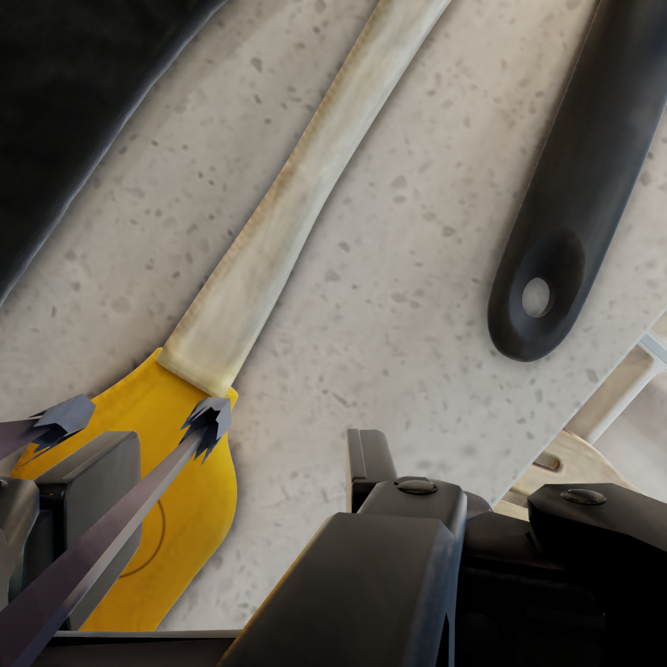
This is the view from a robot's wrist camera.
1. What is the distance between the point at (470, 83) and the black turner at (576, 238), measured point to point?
5.9 centimeters
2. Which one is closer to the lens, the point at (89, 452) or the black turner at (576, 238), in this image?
the point at (89, 452)
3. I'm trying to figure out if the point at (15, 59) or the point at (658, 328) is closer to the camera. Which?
the point at (15, 59)
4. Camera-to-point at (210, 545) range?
21.5 centimeters
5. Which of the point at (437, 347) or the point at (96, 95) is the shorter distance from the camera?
the point at (96, 95)
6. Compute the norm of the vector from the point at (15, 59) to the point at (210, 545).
14.2 centimeters
